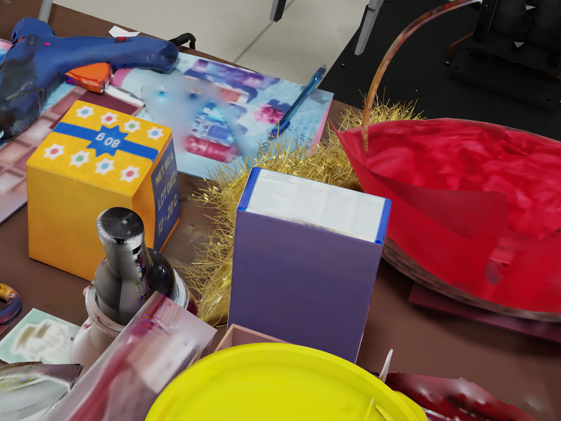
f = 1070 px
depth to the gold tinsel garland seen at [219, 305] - 84.4 centimeters
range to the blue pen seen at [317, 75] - 108.8 centimeters
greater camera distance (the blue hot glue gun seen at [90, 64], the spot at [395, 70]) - The spot at [395, 70]
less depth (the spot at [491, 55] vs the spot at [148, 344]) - The spot at [148, 344]
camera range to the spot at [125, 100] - 103.3 centimeters
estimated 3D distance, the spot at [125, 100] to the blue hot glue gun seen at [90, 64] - 5.7 centimeters
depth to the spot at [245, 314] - 76.4 centimeters
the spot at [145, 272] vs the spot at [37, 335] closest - The spot at [145, 272]
